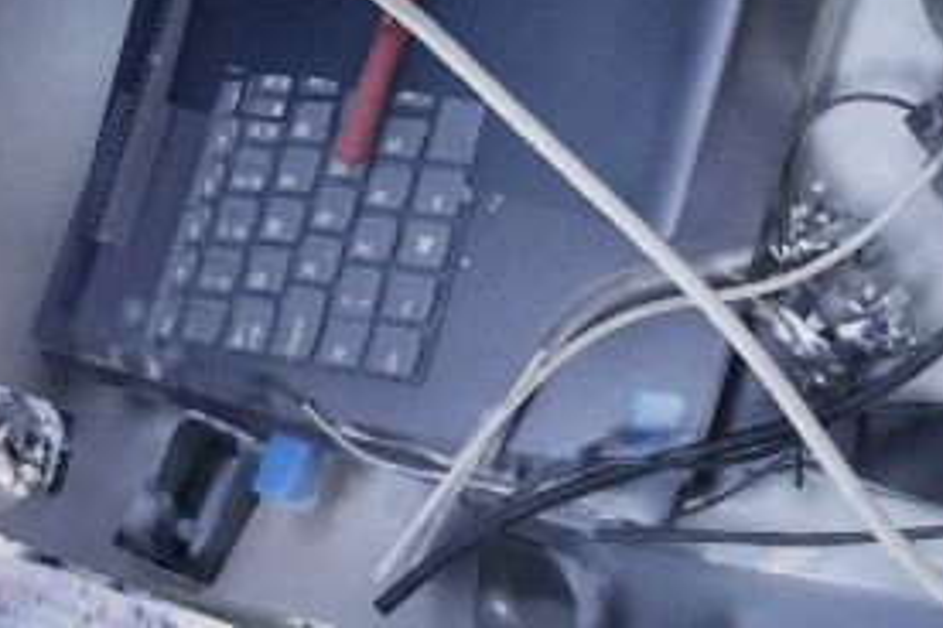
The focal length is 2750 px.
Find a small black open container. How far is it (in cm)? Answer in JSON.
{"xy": [179, 534], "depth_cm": 94.6}
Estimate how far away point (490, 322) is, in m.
0.919
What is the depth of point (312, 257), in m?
0.954
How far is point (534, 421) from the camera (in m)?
0.900
